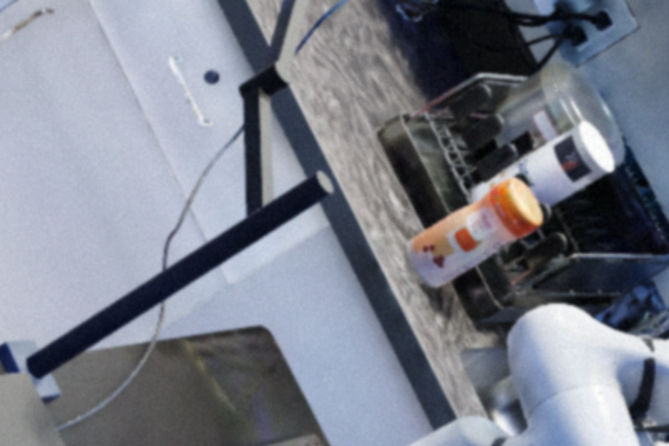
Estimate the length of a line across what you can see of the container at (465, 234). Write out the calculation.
Actual span: about 7.2 cm
Opposite edges: (443, 219), (473, 266)
Span in pixels = sqrt((473 - 443)^2 + (266 - 219)^2) = 56 px
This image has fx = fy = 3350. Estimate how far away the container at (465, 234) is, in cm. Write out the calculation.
Distance from the camera = focal length * actual span / span in pixels = 3350 * 7.2 / 56 = 430.7 cm
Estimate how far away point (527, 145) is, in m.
4.379
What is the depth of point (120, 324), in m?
3.501
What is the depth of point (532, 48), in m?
4.822
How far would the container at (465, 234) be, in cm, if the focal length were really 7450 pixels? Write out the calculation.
Distance from the camera = focal length * actual span / span in pixels = 7450 * 7.2 / 56 = 957.9 cm
